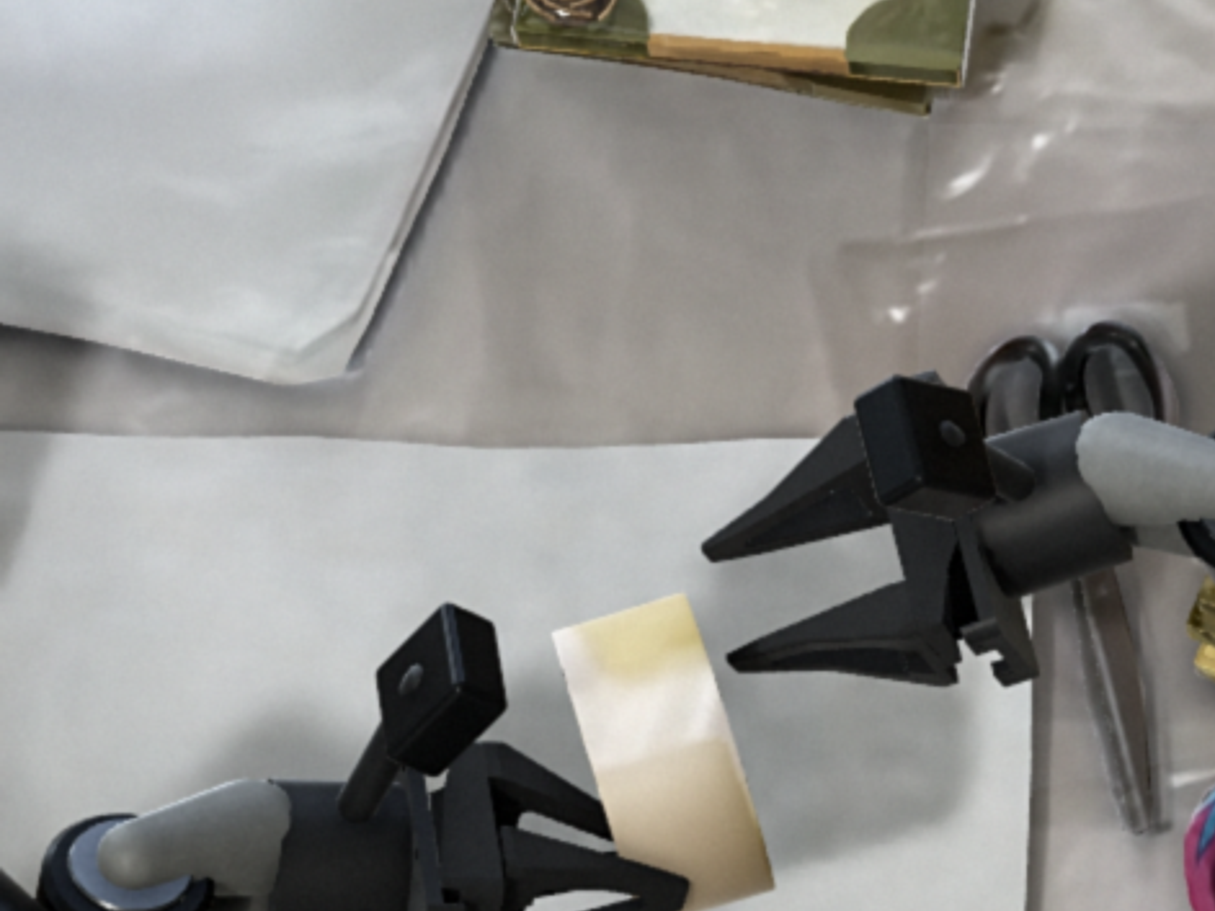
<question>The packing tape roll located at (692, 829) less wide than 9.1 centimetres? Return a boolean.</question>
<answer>True</answer>
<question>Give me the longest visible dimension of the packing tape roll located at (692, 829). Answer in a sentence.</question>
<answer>The object referred to as the packing tape roll located at (692, 829) is roughly 11 centimetres long.</answer>
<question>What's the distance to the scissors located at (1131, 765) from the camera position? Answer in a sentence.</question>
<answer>The image puts the scissors located at (1131, 765) at a depth of 213 centimetres.</answer>
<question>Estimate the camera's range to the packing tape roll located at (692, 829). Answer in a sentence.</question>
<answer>The estimated depth of the packing tape roll located at (692, 829) from the camera is 189 centimetres.</answer>
